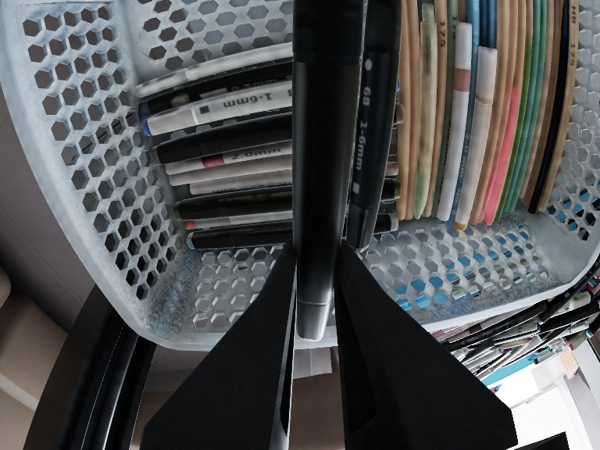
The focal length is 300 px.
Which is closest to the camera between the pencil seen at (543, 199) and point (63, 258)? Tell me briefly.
Should be the pencil seen at (543, 199).
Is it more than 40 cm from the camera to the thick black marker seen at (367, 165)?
no
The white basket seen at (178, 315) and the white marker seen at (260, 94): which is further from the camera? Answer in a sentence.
The white basket lies farther out.
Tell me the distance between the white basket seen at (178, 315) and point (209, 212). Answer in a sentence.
I get 7.5 cm.
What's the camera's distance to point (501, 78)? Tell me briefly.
13.5 cm or so.
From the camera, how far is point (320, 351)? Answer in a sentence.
Its depth is about 108.6 cm.
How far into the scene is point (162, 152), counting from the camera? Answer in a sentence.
It's about 16.3 cm away.
